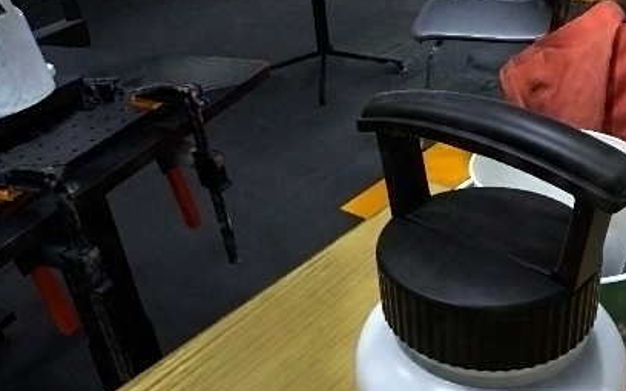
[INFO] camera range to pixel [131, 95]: 870 mm.
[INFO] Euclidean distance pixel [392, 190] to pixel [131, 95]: 707 mm.
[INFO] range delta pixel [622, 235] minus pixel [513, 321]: 133 mm.
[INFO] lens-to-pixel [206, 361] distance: 534 mm.
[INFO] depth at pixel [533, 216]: 210 mm.
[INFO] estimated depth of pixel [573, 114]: 900 mm.
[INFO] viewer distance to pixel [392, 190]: 220 mm.
